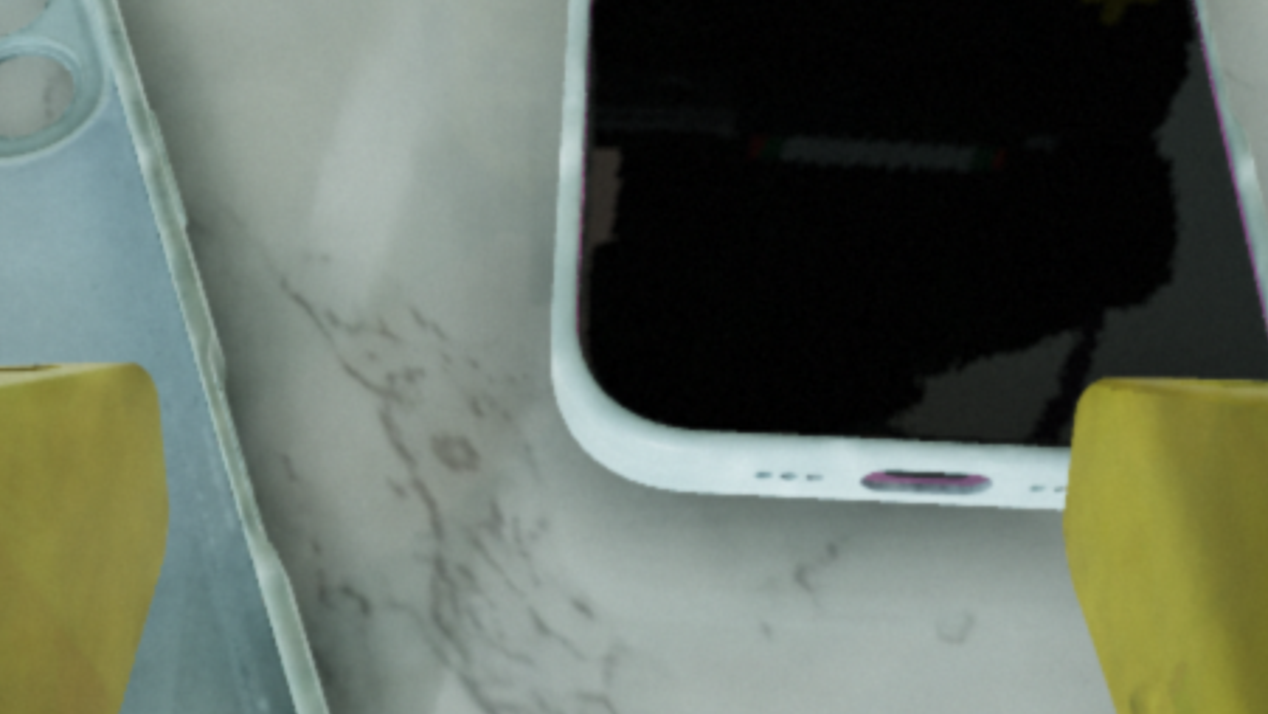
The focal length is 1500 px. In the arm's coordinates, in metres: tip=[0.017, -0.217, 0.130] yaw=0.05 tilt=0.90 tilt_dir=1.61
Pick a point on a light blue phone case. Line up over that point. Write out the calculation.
Light blue phone case: pixel (664, 459)
Where the gripper would land: (601, 679)
Gap right in the image ≈ 0.006 m
Gap up in the image ≈ 0.015 m
Image right, in the arm's axes = (cos(yaw), sin(yaw)) = (cos(0.05), sin(0.05)) = (0.999, 0.050)
Image up, in the arm's axes = (-sin(yaw), cos(yaw)) = (-0.050, 0.999)
Move = gap right · image right + gap up · image up = 0.006 · (0.999, 0.050) + 0.015 · (-0.050, 0.999) = (0.005, 0.015) m
New position = tip + move = (0.017, -0.217) + (0.005, 0.015) = (0.022, -0.202) m
Distance to move = √(0.005² + 0.015²) = 0.016 m
Lined up before moving (within 0.02 m)? 0.016 < 0.02, so yes
